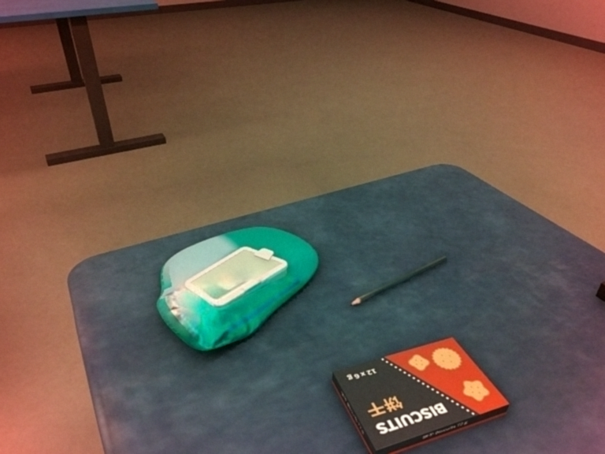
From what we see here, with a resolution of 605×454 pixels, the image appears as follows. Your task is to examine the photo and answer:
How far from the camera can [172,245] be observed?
0.74 meters

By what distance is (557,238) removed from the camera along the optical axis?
0.76m

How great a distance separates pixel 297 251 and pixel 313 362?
175mm

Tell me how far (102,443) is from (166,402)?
0.07 meters

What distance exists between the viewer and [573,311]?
62.7 centimetres

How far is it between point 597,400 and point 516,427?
10.0 centimetres

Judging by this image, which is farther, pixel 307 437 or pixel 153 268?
pixel 153 268

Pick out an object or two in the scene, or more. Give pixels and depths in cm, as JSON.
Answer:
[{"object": "dark pencil", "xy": [423, 269], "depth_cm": 68.6}]

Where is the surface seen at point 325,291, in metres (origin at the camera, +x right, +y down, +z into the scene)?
(0.031, 0.084, 0.658)

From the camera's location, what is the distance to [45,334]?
1.57m

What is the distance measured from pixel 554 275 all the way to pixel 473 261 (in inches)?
4.25

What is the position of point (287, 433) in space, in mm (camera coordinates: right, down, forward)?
(-15, 200, 486)

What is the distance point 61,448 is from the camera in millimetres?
1248

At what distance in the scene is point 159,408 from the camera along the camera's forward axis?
1.668 feet

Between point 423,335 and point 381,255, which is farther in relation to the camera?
point 381,255

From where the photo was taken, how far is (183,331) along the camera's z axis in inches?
21.73

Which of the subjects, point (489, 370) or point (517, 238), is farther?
point (517, 238)

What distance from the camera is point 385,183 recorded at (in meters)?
0.90
